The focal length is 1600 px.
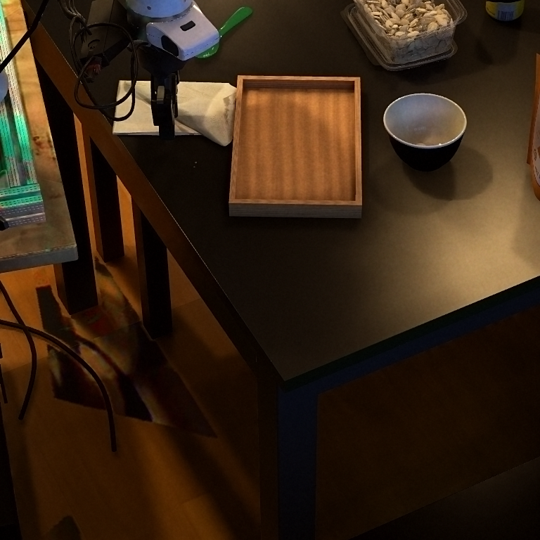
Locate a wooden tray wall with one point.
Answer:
(235, 158)

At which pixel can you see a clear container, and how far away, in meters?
(440, 43), 2.388 meters

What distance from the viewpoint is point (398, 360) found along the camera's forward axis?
7.001 feet

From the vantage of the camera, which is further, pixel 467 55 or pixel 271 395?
pixel 467 55

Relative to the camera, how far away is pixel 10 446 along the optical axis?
9.308ft

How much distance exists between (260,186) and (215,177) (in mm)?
69

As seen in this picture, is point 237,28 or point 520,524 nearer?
point 520,524

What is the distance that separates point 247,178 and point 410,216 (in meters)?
0.23

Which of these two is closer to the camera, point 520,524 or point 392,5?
point 520,524

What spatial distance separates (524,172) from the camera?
2236 millimetres

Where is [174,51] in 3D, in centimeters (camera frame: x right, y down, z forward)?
(-12.5, -28.6, 209.3)

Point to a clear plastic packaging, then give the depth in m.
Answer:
(370, 46), 2.425 m

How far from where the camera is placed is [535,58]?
241.0cm

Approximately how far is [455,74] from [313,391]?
58.6 cm

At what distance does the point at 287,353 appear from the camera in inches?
79.06

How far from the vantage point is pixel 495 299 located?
82.06 inches

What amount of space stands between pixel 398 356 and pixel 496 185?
0.29 m

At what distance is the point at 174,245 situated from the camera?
2.25 metres

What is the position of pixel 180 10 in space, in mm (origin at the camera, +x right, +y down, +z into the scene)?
(-117, -340, 2092)

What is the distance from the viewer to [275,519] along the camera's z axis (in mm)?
2262
